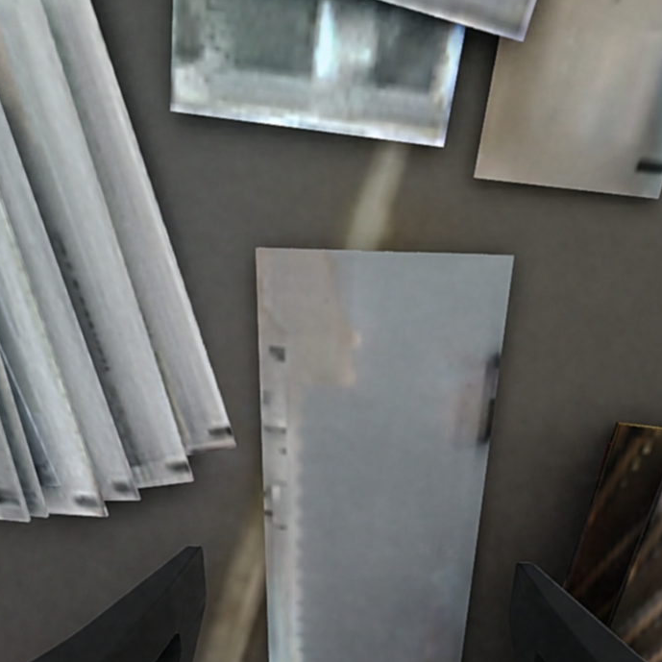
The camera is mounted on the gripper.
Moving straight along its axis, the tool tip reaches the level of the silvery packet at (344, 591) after sixteen millimetres.
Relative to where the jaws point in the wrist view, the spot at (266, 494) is six millimetres up.
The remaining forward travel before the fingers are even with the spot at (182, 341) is seventeen millimetres.
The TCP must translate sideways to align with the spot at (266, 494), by twenty millimetres to the left.
